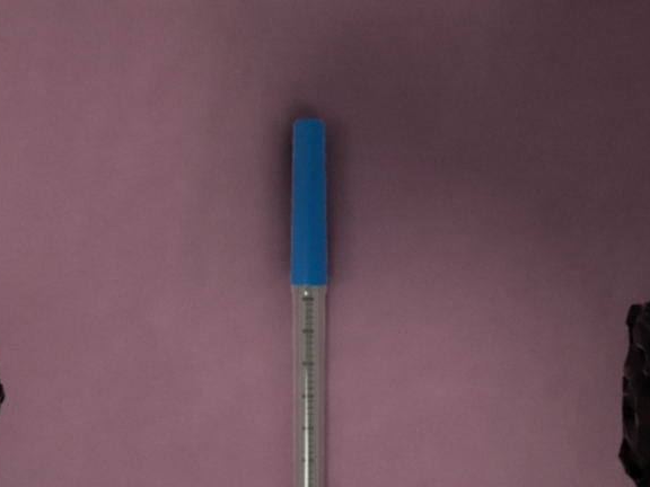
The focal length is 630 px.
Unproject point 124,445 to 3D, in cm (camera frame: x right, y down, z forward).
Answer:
(-5.1, 5.2, 16.0)

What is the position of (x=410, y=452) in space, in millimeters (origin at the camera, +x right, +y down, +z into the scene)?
(22, 54, 162)

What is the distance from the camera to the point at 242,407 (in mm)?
161

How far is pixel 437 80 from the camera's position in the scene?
161 mm

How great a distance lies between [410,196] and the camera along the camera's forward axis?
0.161m

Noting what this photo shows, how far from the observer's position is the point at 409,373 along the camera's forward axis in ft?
0.530

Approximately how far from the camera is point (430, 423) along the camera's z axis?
0.162m

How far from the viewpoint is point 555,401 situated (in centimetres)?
16.2

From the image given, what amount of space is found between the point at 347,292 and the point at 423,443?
44 millimetres

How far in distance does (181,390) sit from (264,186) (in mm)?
57

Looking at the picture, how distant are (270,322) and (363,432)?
1.46 inches

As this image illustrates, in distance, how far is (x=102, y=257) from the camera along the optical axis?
159mm

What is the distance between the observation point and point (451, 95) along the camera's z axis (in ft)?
0.530

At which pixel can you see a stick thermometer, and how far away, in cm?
(305,236), 15.2 cm

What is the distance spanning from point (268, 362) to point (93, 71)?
8.7cm
